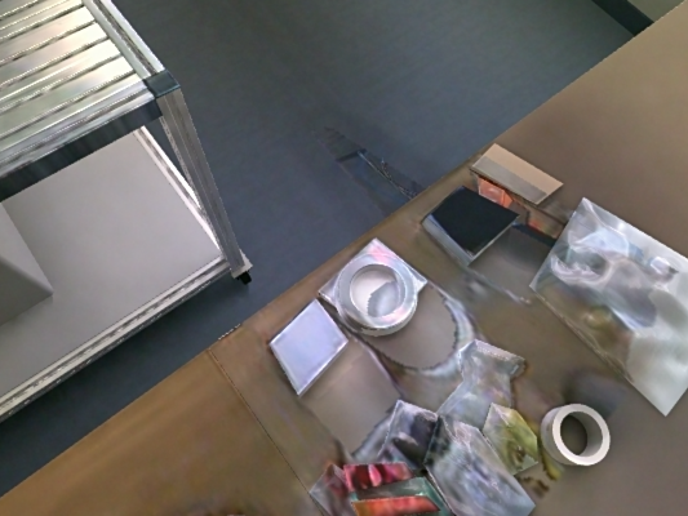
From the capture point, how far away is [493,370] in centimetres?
68.1

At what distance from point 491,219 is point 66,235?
116.4cm

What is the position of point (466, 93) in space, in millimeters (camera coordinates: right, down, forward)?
(441, -592, 1818)

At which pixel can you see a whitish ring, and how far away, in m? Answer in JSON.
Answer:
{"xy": [376, 272], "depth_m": 0.718}

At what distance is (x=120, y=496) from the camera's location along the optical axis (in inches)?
24.14

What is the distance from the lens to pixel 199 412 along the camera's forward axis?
653mm

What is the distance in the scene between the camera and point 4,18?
78.2cm

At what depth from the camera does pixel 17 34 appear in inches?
30.61

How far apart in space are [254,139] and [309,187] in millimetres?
257

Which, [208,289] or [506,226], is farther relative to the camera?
[208,289]

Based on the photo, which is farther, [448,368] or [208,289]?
[208,289]

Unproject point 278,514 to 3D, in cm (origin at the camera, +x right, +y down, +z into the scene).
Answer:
(-7.9, 30.9, 61.3)

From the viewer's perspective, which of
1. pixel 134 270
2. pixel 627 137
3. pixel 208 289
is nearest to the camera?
pixel 627 137

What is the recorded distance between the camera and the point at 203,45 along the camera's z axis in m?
1.84

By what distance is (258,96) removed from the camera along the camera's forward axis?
177.1cm

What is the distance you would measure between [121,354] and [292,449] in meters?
0.95

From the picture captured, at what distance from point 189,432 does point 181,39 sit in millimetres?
1624

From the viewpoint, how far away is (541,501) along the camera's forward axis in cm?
63.2
